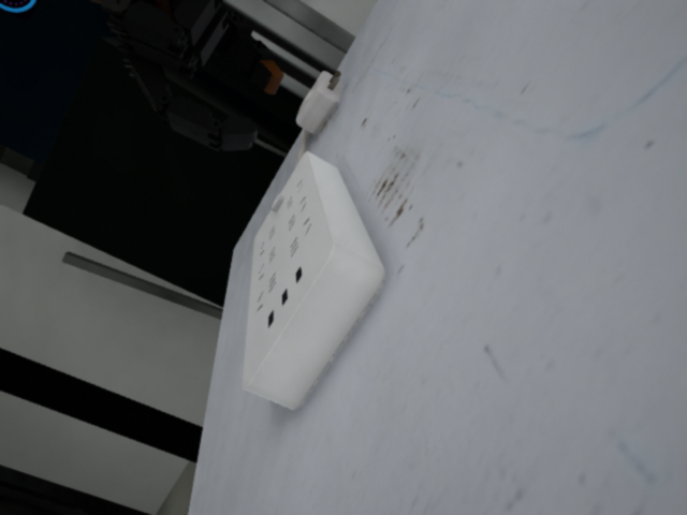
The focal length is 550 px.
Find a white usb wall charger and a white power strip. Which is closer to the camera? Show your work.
White usb wall charger: pixel (325, 99), depth ≈ 56.8 cm
White power strip: pixel (307, 234), depth ≈ 29.5 cm
Compare the depths: 29.5 < 56.8
Closer to the camera: white power strip
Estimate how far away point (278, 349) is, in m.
0.254
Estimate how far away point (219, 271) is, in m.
2.376
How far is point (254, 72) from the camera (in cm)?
60.3
